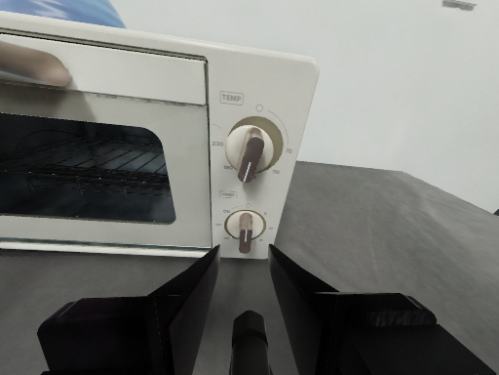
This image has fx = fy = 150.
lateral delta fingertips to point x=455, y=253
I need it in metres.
right by 0.344 metres
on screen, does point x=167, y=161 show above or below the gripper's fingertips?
above
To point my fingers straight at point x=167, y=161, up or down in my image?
up
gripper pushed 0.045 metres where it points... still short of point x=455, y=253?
yes
